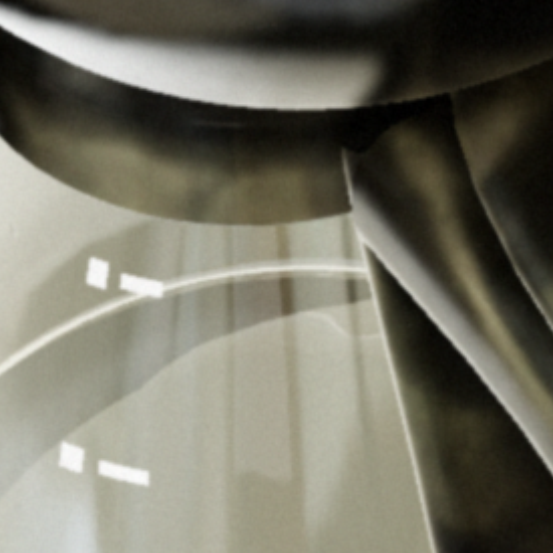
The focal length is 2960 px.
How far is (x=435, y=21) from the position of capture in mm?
261

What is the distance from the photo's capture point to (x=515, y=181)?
28.0cm

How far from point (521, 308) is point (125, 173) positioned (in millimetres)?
51

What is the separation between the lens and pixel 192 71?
0.27 m

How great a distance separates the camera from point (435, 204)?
0.30m

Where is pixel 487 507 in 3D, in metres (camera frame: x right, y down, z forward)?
(0.024, 0.026, 0.332)

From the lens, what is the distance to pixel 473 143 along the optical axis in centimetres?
28.4

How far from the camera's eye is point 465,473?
32.9 cm

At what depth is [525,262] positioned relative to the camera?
277mm

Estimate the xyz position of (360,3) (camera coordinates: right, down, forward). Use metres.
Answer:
(0.007, -0.024, 0.257)

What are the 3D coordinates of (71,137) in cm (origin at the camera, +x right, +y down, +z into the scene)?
(-2.2, -1.5, 31.6)

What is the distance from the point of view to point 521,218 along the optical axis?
27.9 cm

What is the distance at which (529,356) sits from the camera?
285mm
